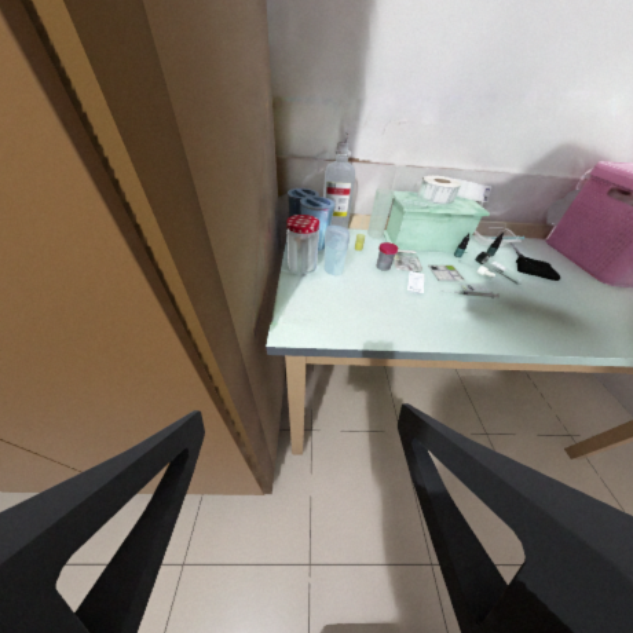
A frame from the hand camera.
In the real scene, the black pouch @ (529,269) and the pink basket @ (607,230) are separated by 221 mm, point to point.
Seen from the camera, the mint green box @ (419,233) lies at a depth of 705 mm.
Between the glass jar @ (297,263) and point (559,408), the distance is 1520 mm.
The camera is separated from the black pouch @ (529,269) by 670 mm.
